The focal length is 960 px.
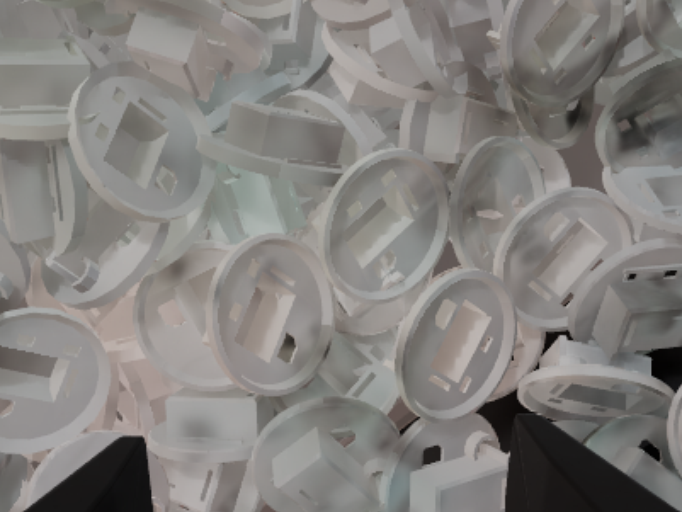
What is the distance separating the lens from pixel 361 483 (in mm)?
199

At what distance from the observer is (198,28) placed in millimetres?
186

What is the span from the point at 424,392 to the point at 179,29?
8.7cm

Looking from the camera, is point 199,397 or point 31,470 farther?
point 31,470

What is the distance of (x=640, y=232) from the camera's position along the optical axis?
0.680 ft

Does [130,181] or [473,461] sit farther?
[473,461]

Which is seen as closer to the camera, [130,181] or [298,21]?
[130,181]

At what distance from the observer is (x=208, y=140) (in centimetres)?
19.4

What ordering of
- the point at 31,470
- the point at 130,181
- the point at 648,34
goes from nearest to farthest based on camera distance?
the point at 130,181, the point at 648,34, the point at 31,470

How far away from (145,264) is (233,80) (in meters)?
0.045

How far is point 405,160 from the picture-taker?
7.82 inches

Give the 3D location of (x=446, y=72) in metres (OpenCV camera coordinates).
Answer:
(0.023, -0.040, 0.208)

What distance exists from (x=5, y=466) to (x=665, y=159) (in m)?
0.173

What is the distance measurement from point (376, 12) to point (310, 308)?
0.064 m

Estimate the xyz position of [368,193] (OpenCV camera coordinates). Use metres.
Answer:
(0.006, -0.013, 0.195)

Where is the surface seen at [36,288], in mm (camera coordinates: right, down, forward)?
(-67, 7, 209)

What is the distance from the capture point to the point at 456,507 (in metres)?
0.199

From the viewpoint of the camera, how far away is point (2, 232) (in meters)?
0.185

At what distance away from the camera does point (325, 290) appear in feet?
0.677

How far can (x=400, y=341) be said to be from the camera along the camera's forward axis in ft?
0.620

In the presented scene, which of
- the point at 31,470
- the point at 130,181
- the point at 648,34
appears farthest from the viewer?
the point at 31,470

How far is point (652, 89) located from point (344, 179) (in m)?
0.067

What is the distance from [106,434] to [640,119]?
137mm
